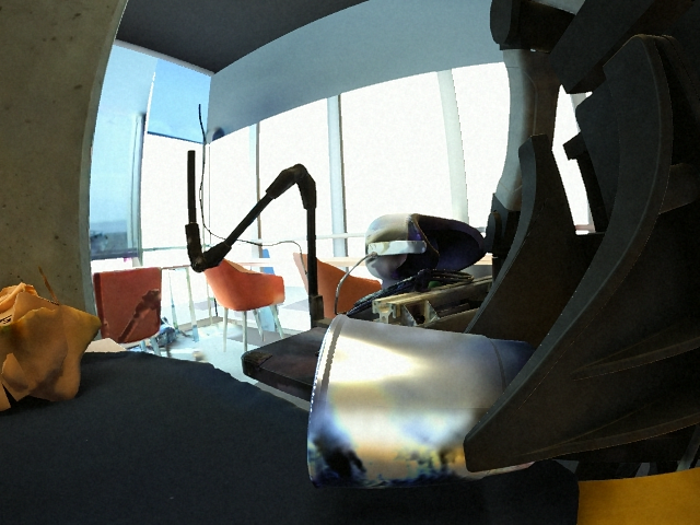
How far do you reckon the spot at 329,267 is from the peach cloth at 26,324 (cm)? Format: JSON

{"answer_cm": 124.6}

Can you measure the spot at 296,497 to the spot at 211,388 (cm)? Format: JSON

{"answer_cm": 14.6}

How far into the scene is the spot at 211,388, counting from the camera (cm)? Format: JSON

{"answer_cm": 22.8}

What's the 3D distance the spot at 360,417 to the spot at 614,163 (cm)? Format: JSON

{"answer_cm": 11.8}

